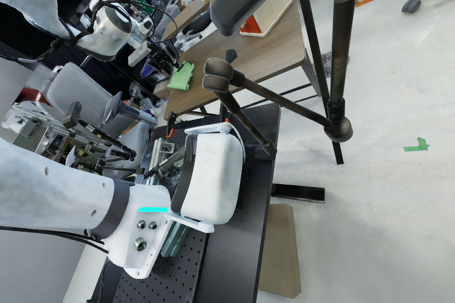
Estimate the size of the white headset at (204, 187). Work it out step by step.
Physical span ≈ 19.3 cm
Endpoints: (195, 228), (221, 122)
Apparent span = √((221 − 195)² + (228 − 122)²) = 109 px
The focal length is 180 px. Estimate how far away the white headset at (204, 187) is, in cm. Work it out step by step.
Depth = focal length × physical span / apparent span = 180 × 19.3 / 109 = 31.9 cm
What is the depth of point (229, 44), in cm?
73.6
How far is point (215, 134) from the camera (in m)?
0.348
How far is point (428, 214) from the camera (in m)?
0.705
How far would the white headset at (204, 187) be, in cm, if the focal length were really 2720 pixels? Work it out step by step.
Depth = focal length × physical span / apparent span = 2720 × 19.3 / 109 = 481.6 cm
